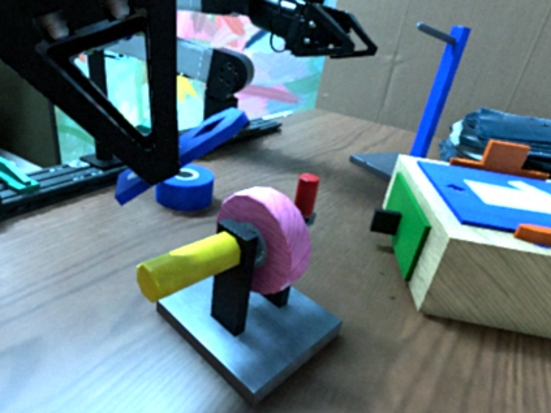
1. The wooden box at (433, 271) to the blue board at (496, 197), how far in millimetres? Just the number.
134
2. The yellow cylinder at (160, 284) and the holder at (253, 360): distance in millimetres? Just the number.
94
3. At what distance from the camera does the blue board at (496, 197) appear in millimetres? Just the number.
390
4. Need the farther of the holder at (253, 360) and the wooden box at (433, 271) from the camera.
wooden box
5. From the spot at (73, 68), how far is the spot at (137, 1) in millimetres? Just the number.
75
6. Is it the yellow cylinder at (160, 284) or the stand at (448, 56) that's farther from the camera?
stand
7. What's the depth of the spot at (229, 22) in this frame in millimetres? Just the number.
1293
